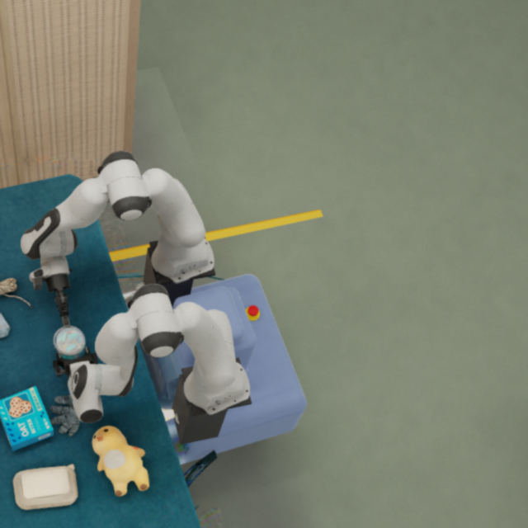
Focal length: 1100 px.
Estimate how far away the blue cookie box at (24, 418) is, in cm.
350.8
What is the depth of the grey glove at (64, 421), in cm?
371.9
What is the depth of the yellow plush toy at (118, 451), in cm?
344.2
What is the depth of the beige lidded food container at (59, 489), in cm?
335.5
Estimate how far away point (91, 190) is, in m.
3.312
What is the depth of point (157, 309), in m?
3.120
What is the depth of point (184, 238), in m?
3.561
